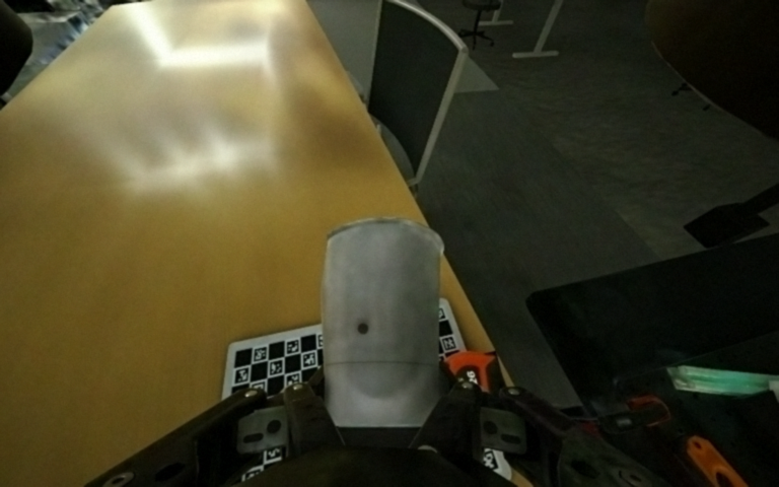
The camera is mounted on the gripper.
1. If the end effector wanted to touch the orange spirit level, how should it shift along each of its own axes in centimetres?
Right: 36.3 centimeters, down: 14.2 centimeters and forward: 13.2 centimeters.
